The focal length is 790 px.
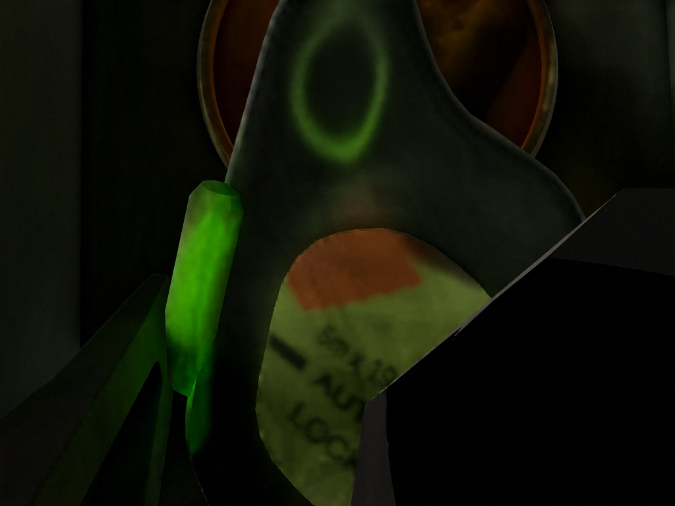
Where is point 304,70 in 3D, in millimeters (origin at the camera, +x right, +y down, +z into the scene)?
(-4, -24, 104)

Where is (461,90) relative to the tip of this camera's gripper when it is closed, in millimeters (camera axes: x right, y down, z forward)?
(16, -41, 22)

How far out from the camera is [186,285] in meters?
0.112

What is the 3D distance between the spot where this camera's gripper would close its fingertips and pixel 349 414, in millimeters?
28

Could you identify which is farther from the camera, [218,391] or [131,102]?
[131,102]

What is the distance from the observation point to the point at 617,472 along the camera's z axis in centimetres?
2.5

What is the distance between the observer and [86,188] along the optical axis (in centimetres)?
17.4

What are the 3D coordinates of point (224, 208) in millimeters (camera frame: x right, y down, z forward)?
(-15, -6, 107)

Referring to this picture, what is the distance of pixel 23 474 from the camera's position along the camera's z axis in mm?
85

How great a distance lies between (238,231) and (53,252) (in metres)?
0.063

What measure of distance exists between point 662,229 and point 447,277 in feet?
0.304

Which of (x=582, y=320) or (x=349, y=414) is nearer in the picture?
(x=582, y=320)

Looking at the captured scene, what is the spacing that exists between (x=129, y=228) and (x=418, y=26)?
9.3 cm

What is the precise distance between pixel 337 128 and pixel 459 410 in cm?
8.6

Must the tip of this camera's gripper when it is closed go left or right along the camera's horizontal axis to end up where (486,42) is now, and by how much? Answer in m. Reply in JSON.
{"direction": "right", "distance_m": 0.022}

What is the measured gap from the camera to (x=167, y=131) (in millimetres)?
175

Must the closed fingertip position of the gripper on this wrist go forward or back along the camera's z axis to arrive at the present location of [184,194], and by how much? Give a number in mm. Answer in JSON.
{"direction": "forward", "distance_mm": 34}

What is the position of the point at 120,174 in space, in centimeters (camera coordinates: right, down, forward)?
(-4.8, -1.7, 17.4)

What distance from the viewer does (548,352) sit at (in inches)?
0.90

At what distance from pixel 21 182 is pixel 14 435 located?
0.064 m

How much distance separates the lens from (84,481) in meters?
0.095

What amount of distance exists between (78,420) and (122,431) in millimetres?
33

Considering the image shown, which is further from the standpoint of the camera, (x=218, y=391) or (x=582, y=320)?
(x=218, y=391)

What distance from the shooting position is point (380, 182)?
0.108 metres

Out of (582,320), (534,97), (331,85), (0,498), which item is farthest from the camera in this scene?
(534,97)

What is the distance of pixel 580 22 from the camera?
0.176 m

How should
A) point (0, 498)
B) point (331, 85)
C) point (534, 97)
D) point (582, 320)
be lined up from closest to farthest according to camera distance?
point (582, 320) < point (0, 498) < point (331, 85) < point (534, 97)
